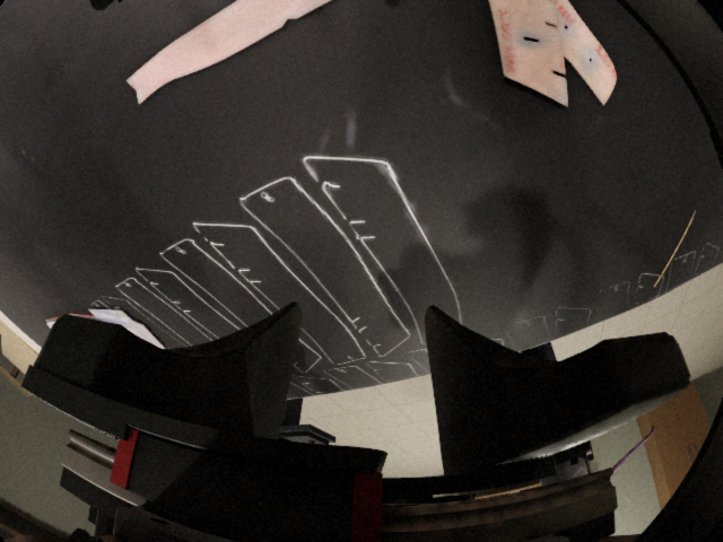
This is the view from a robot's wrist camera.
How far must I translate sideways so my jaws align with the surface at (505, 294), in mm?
132 millimeters to the right.
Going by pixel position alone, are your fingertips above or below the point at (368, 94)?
Below.
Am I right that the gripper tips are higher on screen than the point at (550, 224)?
No.
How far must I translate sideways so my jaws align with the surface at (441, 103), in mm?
42 millimeters to the right.
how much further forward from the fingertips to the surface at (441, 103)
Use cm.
About 9.5 centimeters.
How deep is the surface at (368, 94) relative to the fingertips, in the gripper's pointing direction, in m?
About 0.096 meters.
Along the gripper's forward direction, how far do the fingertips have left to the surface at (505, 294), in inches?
About 3.3 inches.
